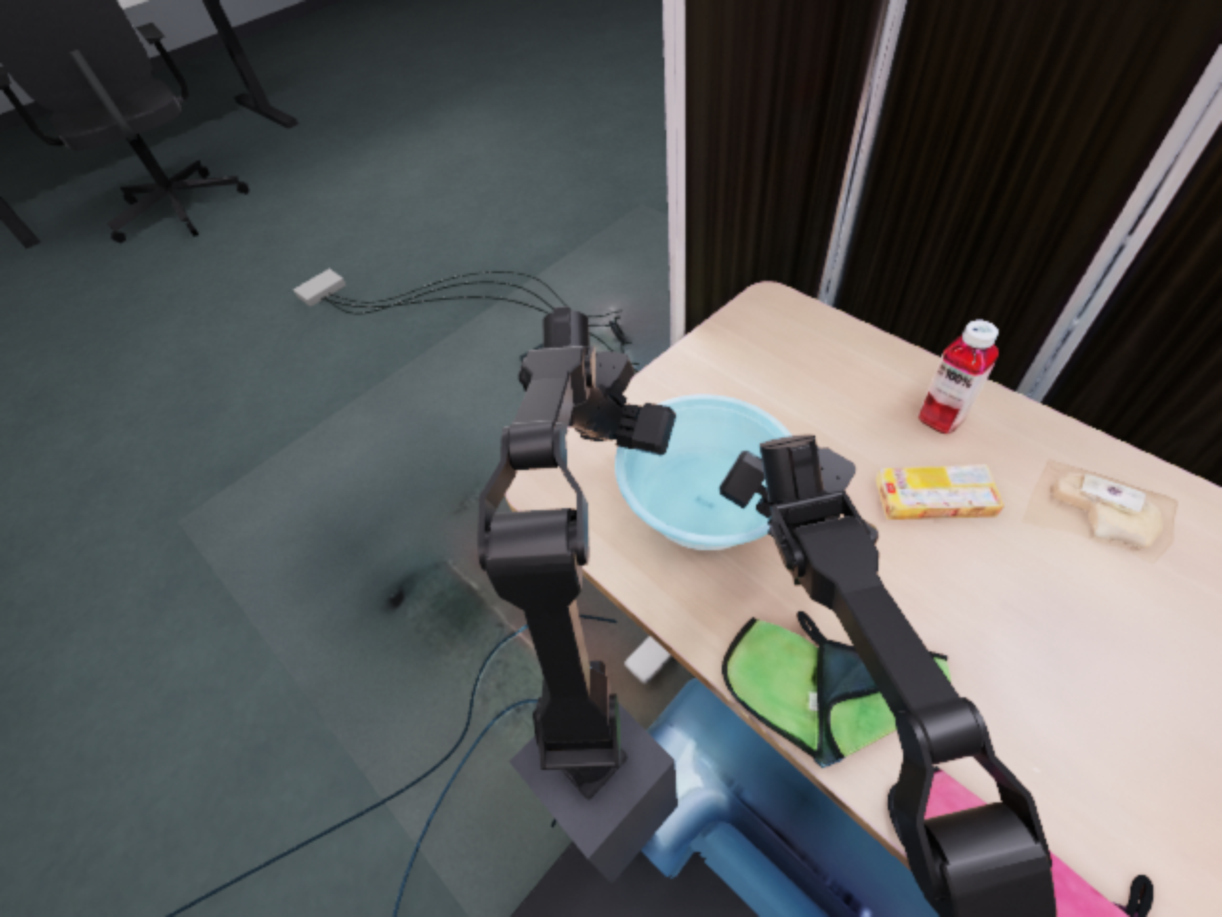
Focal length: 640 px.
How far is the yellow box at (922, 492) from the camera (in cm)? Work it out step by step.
Physical size ≈ 15.8 cm
Edge pixels: (880, 494), (998, 490)
Size in the image = sqrt((998 - 880)^2 + (494 - 490)^2) = 118 px
Distance = focal length * physical size / size in the image = 640 * 15.8 / 118 = 85.7 cm
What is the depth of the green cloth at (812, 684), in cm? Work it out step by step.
Physical size ≈ 13.9 cm
Edge pixels: (777, 733), (844, 643)
Size in the image = sqrt((844 - 777)^2 + (733 - 643)^2) = 112 px
Distance = focal length * physical size / size in the image = 640 * 13.9 / 112 = 79.4 cm
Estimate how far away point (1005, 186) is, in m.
1.198
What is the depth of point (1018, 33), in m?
1.043
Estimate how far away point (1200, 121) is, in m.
0.956
